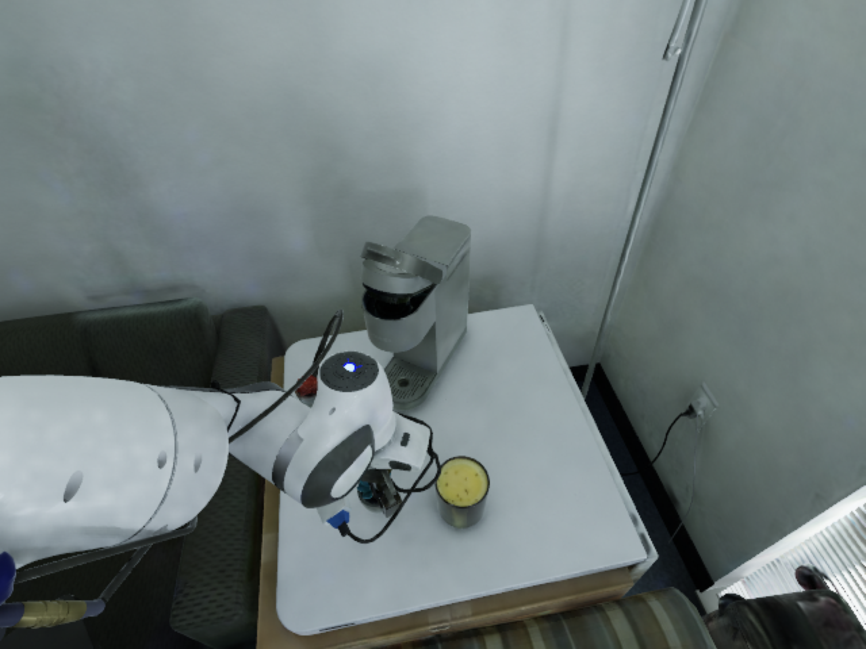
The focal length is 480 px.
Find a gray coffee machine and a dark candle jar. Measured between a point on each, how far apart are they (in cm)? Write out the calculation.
Gray coffee machine: pixel (403, 292), depth: about 75.5 cm
Dark candle jar: pixel (466, 482), depth: about 78.7 cm
Offset across the image: about 32.4 cm
Depth offset = 78.7 - 75.5 = 3.2 cm
Distance = sqrt(offset across the image^2 + depth offset^2) = sqrt(32.4^2 + 3.2^2) = 32.6 cm
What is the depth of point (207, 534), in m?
0.890
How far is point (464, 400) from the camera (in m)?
1.004
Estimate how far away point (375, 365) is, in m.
0.573
